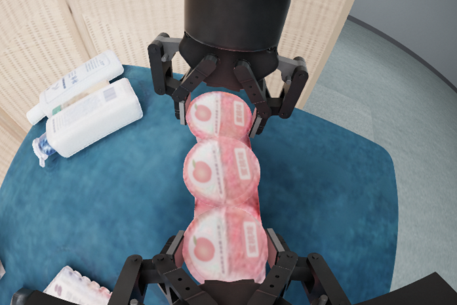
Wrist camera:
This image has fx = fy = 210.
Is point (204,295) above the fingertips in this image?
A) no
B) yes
A
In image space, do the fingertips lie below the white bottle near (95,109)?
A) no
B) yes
B
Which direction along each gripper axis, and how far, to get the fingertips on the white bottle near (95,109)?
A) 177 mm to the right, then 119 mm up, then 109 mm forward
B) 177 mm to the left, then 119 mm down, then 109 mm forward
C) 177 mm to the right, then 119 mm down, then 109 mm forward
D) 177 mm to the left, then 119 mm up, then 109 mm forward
D
